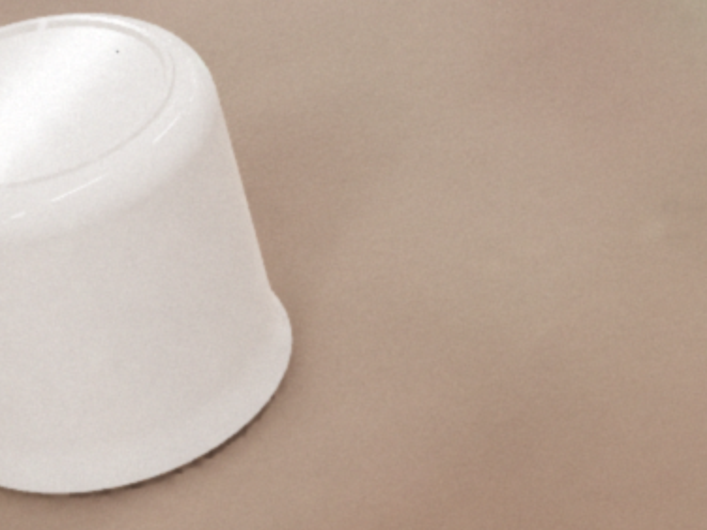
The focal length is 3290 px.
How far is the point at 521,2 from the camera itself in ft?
3.023

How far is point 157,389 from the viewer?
2.531 ft

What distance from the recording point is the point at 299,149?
2.898ft

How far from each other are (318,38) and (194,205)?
0.580 feet

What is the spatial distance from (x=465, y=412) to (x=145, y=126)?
0.104 meters

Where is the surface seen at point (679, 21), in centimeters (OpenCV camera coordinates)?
(8.9, -6.6, 89.9)

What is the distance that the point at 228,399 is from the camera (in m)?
0.786

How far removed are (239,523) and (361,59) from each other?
0.630 feet

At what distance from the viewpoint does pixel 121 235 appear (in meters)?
0.747

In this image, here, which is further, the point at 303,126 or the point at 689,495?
the point at 303,126

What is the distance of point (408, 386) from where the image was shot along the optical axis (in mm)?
793

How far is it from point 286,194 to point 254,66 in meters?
0.065

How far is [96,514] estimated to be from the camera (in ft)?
2.547

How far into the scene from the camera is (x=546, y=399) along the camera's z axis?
2.558 feet

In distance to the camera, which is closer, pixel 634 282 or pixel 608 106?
pixel 634 282

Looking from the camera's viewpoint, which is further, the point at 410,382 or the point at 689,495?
the point at 410,382

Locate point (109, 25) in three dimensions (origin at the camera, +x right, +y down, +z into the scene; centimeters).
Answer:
(-5.8, -5.8, 79.0)
